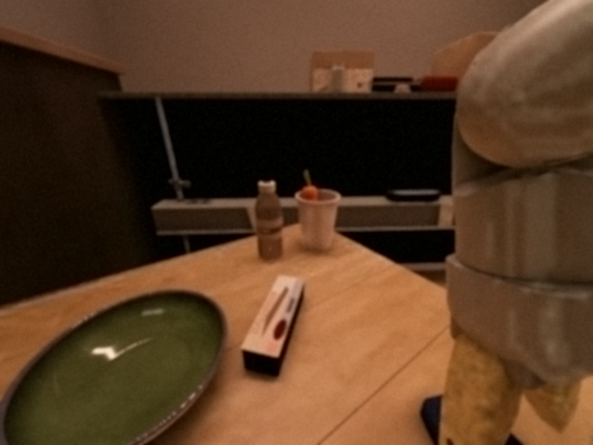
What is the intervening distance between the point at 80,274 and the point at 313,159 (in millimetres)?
932

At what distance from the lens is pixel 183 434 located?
0.24 m

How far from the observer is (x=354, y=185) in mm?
1085

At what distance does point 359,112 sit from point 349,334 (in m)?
0.88

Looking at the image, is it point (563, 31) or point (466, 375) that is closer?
point (563, 31)

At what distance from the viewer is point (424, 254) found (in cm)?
124.6

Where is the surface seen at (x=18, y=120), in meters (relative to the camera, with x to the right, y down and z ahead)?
(-0.707, -0.261, 0.606)

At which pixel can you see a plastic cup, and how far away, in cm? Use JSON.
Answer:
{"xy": [317, 213], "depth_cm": 52.1}

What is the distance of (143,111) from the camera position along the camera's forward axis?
103.1cm

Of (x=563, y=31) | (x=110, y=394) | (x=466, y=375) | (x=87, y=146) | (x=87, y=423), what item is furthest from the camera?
(x=87, y=146)

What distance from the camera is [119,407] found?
256mm

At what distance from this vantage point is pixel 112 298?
0.42 meters

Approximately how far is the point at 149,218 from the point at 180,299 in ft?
3.23

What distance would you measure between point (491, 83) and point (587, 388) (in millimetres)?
395

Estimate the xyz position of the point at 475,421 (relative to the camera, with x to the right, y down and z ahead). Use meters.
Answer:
(0.126, 0.139, 0.167)

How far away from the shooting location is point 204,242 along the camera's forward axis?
3.831 ft

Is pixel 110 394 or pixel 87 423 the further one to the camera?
pixel 110 394

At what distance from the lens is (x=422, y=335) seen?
34.9 cm
